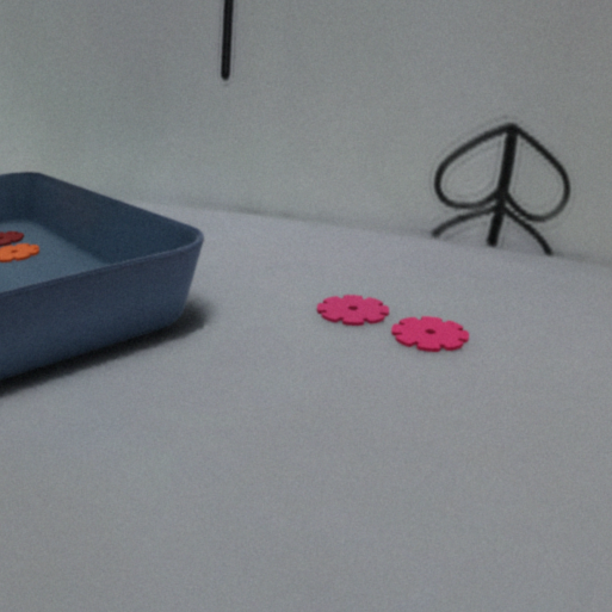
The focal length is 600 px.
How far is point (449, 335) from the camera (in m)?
0.257
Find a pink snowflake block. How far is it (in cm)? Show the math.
Pixel: (452, 338)
Edge pixels: (392, 334), (468, 334)
Span in the image = 468 - 392 = 76 px
Physical span: about 3.3 cm
Depth = focal length * physical span / span in the image = 600 * 3.3 / 76 = 26.1 cm
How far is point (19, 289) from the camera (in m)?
0.181
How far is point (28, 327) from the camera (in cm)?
19.1
